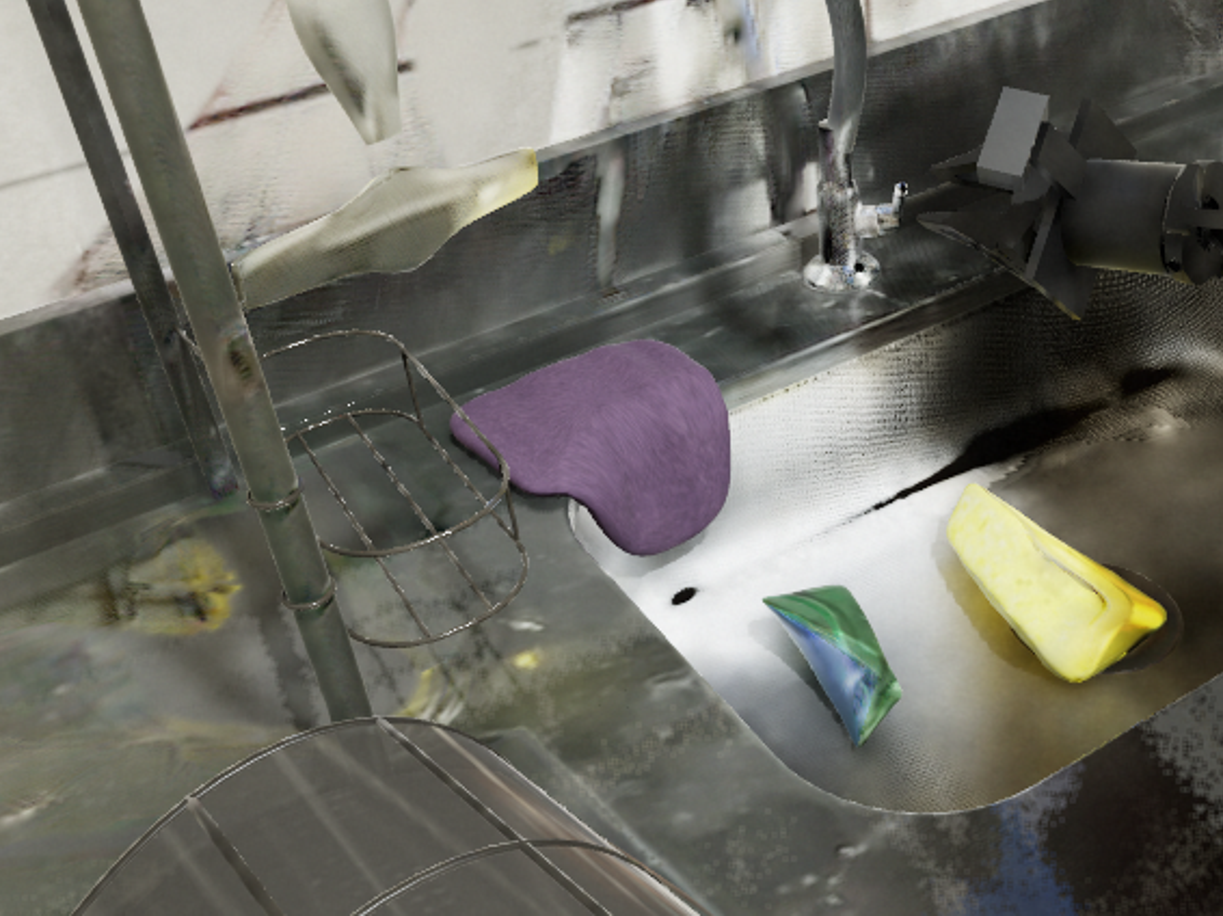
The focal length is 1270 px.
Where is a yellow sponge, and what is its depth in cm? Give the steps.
Pixel: (1090, 605)
Opposite edges: (946, 532), (1127, 652)
Span in the image = sqrt((1127 - 946)^2 + (652 - 532)^2) = 217 px
Physical span: about 11.9 cm
Depth = focal length * physical span / span in the image = 1270 * 11.9 / 217 = 69.6 cm
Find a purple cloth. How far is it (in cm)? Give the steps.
Pixel: (565, 435)
Opposite edges: (572, 358), (658, 552)
Span in the image = sqrt((658 - 572)^2 + (552 - 358)^2) = 212 px
Physical span: about 12.5 cm
Depth = focal length * physical span / span in the image = 1270 * 12.5 / 212 = 74.9 cm
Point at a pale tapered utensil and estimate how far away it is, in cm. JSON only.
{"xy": [342, 16], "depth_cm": 34.8}
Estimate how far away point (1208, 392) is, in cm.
88.0
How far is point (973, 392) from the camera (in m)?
0.846
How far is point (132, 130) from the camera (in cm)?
35.1
